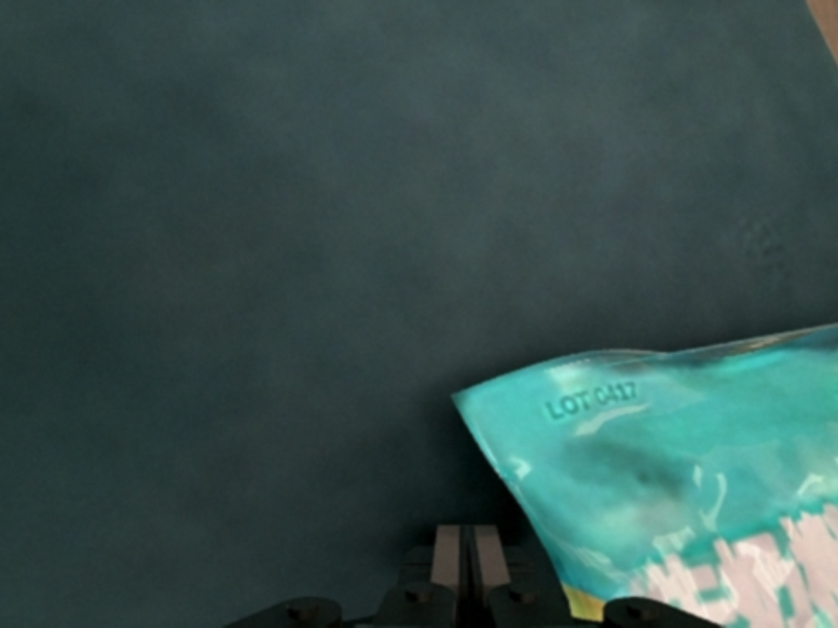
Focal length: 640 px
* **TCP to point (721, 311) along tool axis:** 4.9cm
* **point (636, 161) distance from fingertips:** 12.1cm
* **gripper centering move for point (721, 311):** 7.8cm right and 6.1cm up
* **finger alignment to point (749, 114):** 9.0cm right and 12.3cm up
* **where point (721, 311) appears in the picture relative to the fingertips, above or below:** above
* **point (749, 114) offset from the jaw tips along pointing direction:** 5.5cm
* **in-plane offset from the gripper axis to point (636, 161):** 4.9cm right and 10.4cm up
